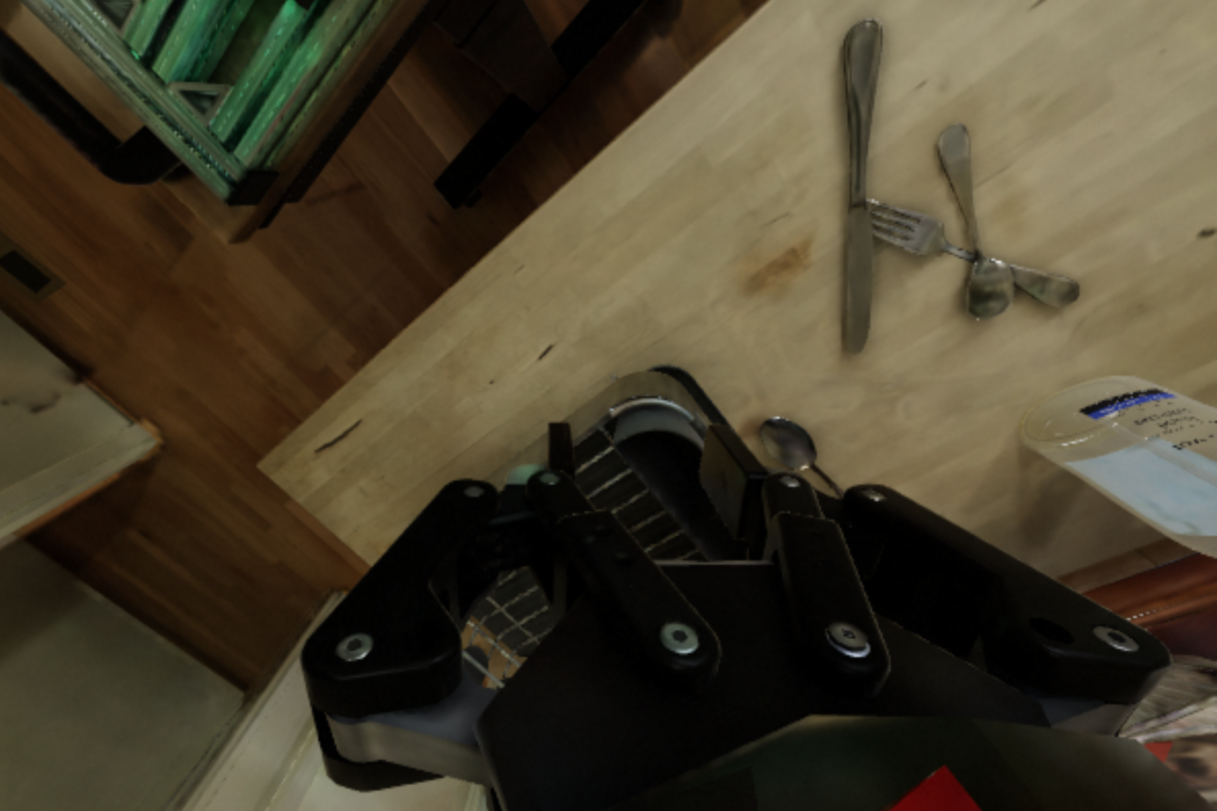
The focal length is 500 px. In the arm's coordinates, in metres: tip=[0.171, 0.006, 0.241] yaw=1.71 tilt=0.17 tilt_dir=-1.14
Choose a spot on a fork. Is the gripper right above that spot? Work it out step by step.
Fork: at (930, 239)
Where the gripper would land: (628, 281)
Offset right in the picture ≈ 0.242 m
Offset up in the picture ≈ 0.048 m
Picture right, in the arm's axes = (cos(yaw), sin(yaw)) = (cos(1.71), sin(1.71)) = (-0.139, 0.990)
Picture up, in the arm's axes = (-sin(yaw), cos(yaw)) = (-0.990, -0.139)
Move = offset right * picture right + offset up * picture up = 0.242 * (-0.139, 0.990) + 0.048 * (-0.990, -0.139) = (-0.081, 0.233) m
New position = tip + move = (0.171, 0.006) + (-0.081, 0.233) = (0.090, 0.239) m
Length of the move = sqrt((-0.081)^2 + 0.233^2) = 0.247 m
Lined up (within 0.02 m)? 0.247 >= 0.02, so no
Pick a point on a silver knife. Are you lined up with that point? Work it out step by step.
Silver knife: at (862, 95)
Where the gripper would land: (628, 281)
Offset right in the picture ≈ 0.160 m
Offset up in the picture ≈ 0.143 m
Picture right, in the arm's axes = (cos(yaw), sin(yaw)) = (cos(1.71), sin(1.71)) = (-0.139, 0.990)
Picture up, in the arm's axes = (-sin(yaw), cos(yaw)) = (-0.990, -0.139)
Move = offset right * picture right + offset up * picture up = 0.160 * (-0.139, 0.990) + 0.143 * (-0.990, -0.139) = (-0.164, 0.139) m
New position = tip + move = (0.171, 0.006) + (-0.164, 0.139) = (0.007, 0.145) m
Length of the move = sqrt((-0.164)^2 + 0.139^2) = 0.215 m
Lined up (within 0.02 m)? 0.215 >= 0.02, so no
